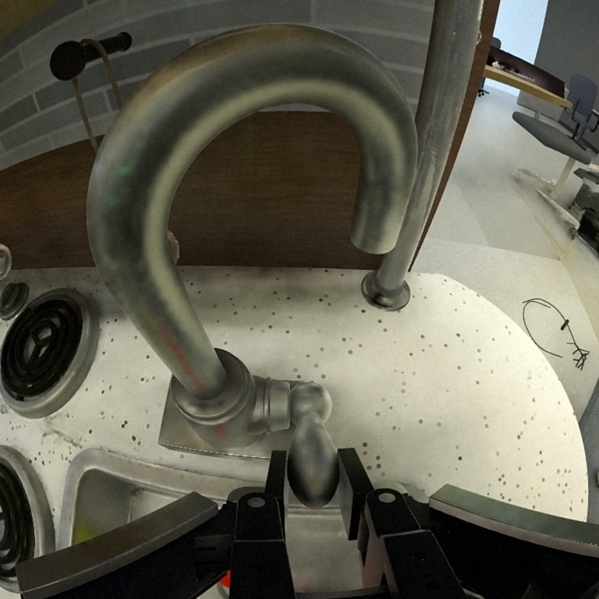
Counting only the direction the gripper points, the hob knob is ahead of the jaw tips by 10.7cm.
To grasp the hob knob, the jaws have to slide left.
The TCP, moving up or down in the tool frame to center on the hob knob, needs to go 7.7cm up.
